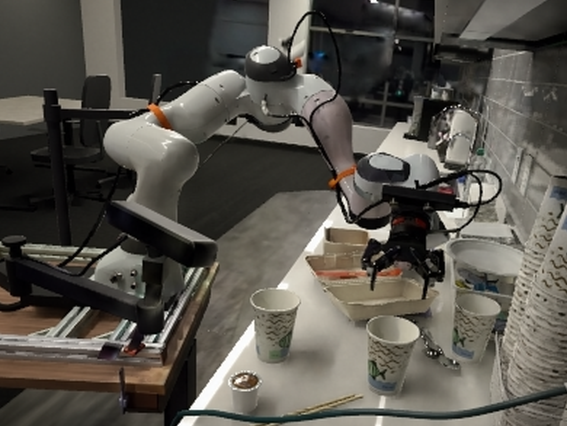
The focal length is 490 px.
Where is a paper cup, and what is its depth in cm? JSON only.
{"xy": [268, 306], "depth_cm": 90.9}
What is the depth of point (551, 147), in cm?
121.7
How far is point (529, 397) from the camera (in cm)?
52.0
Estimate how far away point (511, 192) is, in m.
1.650
